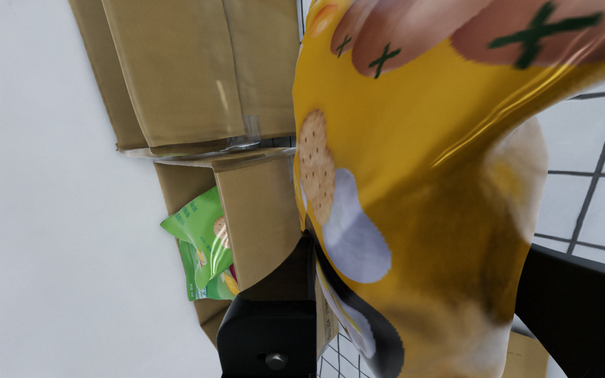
1. The spot at 287,327 closer than 3 in to the lens? Return a boolean.
true
2. Find the difference in distance from the camera, the spot at 260,231 versus the spot at 329,253.
4.8 in
3. Measure the straight-line distance from the spot at 180,6 to the spot at 287,327.
8.3 in
4. What is the depth separation between the spot at 180,6 and the spot at 65,165, the farther of the two?
3.5 in
5. the spot at 205,125 further than 5 in from cam
Return a boolean.
true
6. Could you estimate how far the spot at 501,318 is from the camera?
2.4 in
7. What is the distance between the spot at 329,253 and the spot at 501,318, measured point to point?
2.2 in
